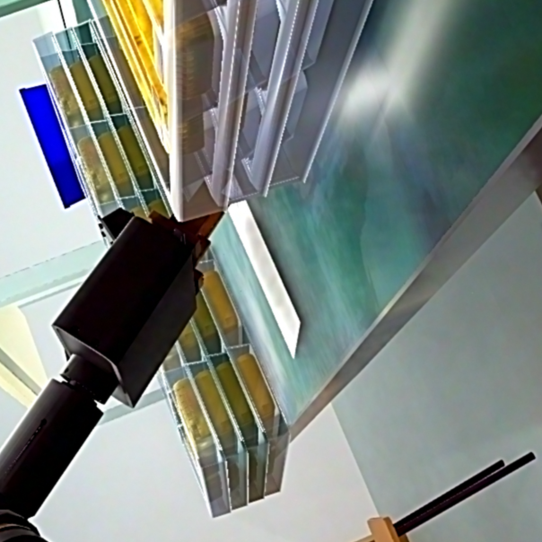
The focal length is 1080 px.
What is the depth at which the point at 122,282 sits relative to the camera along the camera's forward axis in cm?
66.8

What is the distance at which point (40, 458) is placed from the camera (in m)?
0.683

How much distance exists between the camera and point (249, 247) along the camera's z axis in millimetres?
802

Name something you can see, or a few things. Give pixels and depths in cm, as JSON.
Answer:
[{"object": "tray", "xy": [211, 326], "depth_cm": 104.0}]

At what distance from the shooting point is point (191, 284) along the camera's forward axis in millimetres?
738

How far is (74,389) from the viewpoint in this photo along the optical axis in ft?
2.305

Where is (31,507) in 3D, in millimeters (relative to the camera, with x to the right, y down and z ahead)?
(-150, 148, 683)

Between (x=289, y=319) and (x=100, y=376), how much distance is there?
0.136 metres

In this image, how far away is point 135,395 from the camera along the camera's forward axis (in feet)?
2.483

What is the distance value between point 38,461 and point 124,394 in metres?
0.084

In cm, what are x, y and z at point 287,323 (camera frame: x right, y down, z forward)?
(1.2, 3.7, 76.5)

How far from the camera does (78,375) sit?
2.304 ft

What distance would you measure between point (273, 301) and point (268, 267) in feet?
0.151

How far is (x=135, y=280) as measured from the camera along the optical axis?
668 millimetres

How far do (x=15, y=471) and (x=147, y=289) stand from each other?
0.463 feet
